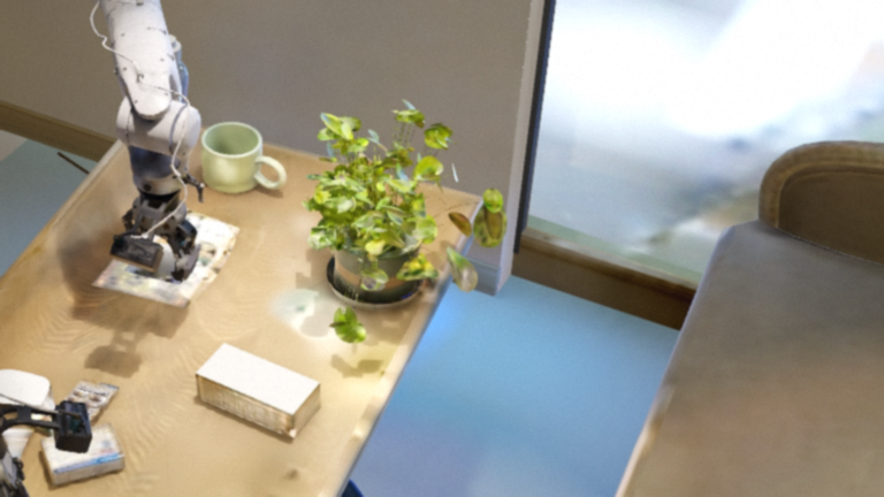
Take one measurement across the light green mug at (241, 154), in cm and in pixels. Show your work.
Real size ≈ 11.9 cm
Edge pixels: (238, 123), (246, 190)
Size in pixels = √((246 − 238)² + (190 − 123)²) = 67 px
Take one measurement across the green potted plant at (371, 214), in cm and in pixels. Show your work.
Real size ≈ 27.3 cm
Edge pixels: (368, 301), (375, 132)
Size in pixels = √((375 − 368)² + (301 − 132)²) = 169 px
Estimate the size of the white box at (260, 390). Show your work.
Real size ≈ 17.6 cm
Edge pixels: (202, 365), (315, 414)
Size in pixels = √((315 − 202)² + (414 − 365)²) = 123 px
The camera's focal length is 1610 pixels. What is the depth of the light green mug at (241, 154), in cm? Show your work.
Distance = focal length × real size ÷ size in pixels = 1610 × 11.9 ÷ 67 = 286.0 cm
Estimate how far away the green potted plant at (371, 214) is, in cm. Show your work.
Distance = focal length × real size ÷ size in pixels = 1610 × 27.3 ÷ 169 = 260.1 cm
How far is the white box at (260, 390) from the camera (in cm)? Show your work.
Distance = focal length × real size ÷ size in pixels = 1610 × 17.6 ÷ 123 = 230.4 cm
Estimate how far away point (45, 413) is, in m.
1.889
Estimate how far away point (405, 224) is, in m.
2.338
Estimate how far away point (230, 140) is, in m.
2.750
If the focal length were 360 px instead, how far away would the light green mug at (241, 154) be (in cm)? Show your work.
Distance = focal length × real size ÷ size in pixels = 360 × 11.9 ÷ 67 = 63.9 cm
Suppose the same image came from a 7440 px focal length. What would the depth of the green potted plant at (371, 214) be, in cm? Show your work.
Distance = focal length × real size ÷ size in pixels = 7440 × 27.3 ÷ 169 = 1201.8 cm
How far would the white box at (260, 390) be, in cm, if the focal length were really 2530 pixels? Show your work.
Distance = focal length × real size ÷ size in pixels = 2530 × 17.6 ÷ 123 = 362.0 cm
